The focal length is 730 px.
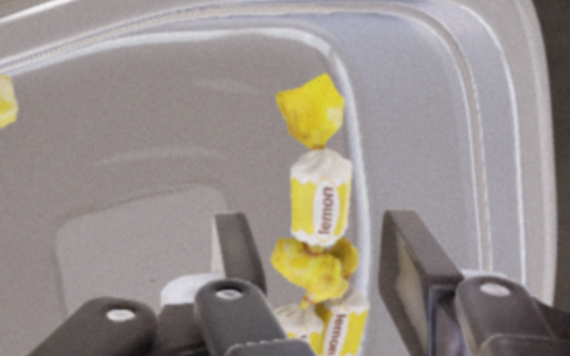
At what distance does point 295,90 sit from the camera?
0.187 meters

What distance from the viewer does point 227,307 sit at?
4.62 inches

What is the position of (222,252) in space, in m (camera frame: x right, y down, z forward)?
(-0.013, 0.015, 0.145)

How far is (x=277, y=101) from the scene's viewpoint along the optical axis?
19.0 centimetres

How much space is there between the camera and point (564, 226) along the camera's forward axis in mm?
256

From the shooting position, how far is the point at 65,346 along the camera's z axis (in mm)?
105

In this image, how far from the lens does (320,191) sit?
189 millimetres

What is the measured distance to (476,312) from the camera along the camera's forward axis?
12.1cm

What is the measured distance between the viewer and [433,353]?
0.141 m

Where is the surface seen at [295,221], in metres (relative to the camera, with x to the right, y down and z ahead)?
(0.002, 0.012, 0.195)

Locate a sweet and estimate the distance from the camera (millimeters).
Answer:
[300, 108], 187 millimeters
